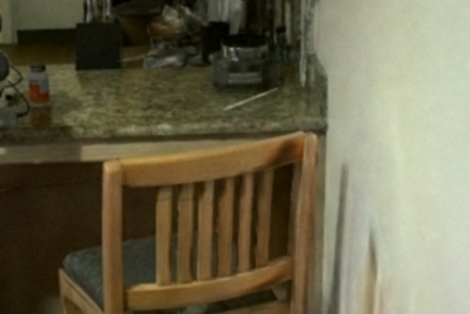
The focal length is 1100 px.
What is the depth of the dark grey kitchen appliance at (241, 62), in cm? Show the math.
Actual span ≈ 16.9 cm
Edges: (212, 62), (277, 62)
Span in pixels = 277 − 212 = 65 px
Distance = focal length × actual span / span in pixels = 1100 × 16.9 / 65 = 286.0 cm
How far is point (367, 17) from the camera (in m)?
2.141
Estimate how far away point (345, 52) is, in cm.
238.4
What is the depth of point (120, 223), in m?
2.273
